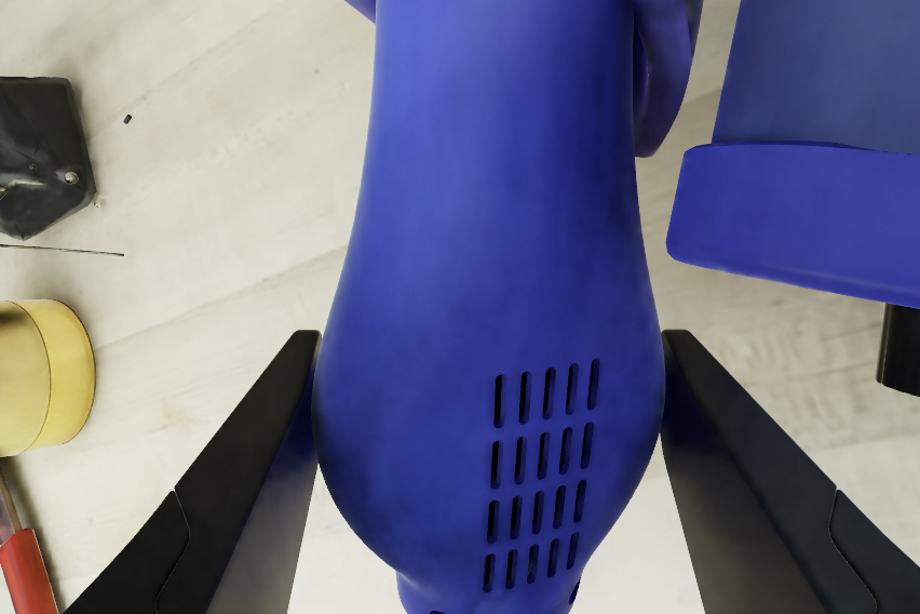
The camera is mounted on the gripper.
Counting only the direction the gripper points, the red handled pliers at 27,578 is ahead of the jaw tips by 2.1 inches.
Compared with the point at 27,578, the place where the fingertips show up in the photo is higher.
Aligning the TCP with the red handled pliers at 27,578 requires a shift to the left.
